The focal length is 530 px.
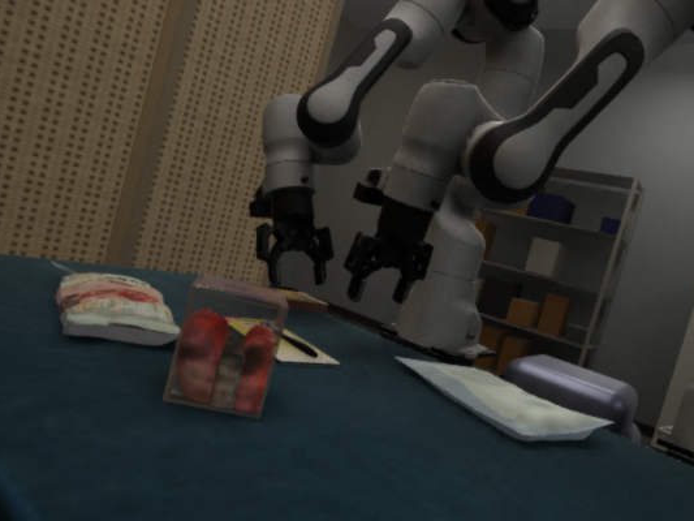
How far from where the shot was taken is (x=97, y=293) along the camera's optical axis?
2.045ft

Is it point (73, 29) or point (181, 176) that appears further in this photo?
point (181, 176)

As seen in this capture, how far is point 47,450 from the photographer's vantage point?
32.9 centimetres

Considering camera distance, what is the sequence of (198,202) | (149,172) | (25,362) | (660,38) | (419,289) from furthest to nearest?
(198,202) → (149,172) → (419,289) → (660,38) → (25,362)

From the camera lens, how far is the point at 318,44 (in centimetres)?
160.8

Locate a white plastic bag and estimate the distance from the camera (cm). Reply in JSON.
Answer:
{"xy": [499, 397], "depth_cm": 66.0}

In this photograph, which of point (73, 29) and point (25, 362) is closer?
point (25, 362)

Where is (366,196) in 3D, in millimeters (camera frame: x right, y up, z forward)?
(29, 97, 799)

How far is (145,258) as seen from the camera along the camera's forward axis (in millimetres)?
1352

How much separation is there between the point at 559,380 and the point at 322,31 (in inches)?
47.79

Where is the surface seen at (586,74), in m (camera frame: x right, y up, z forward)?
(0.286, 0.221, 0.634)

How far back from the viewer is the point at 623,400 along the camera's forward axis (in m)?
0.875

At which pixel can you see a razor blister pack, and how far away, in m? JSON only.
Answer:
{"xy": [297, 348], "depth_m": 0.697}

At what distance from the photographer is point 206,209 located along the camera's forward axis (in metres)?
1.452

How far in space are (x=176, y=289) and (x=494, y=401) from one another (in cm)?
54.8

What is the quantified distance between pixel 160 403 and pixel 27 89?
0.910m

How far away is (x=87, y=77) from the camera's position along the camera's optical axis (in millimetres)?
1144

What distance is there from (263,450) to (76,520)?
0.153 meters

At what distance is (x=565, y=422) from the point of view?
636 millimetres
